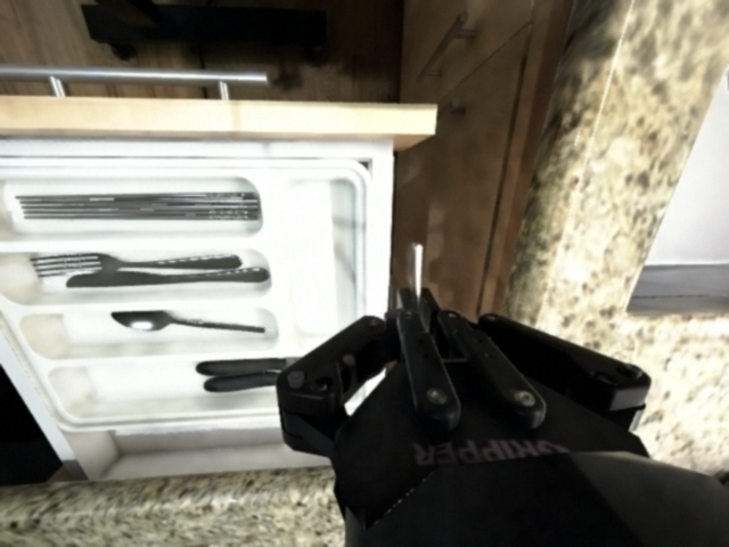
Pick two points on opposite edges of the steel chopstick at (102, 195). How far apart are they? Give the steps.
Real size ~ 23.0 cm
Edges: (15, 197), (256, 194)
Apparent size = sqrt((256 - 15)**2 + (197 - 194)**2) = 241 px
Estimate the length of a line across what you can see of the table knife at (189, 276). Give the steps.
Real size ~ 22.0 cm
Edges: (68, 280), (269, 275)
Apparent size = sqrt((269 - 68)**2 + (280 - 275)**2) = 201 px
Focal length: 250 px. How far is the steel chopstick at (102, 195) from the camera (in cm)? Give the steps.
Depth = focal length * real size / apparent size = 250 * 23.0 / 241 = 23.9 cm
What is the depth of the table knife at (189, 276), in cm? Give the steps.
Depth = focal length * real size / apparent size = 250 * 22.0 / 201 = 27.4 cm
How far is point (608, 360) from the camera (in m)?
0.090
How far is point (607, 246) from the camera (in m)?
0.191
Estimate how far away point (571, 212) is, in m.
0.179
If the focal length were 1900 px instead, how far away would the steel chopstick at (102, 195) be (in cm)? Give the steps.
Depth = focal length * real size / apparent size = 1900 * 23.0 / 241 = 181.3 cm
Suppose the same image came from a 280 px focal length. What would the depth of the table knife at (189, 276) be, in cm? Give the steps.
Depth = focal length * real size / apparent size = 280 * 22.0 / 201 = 30.6 cm
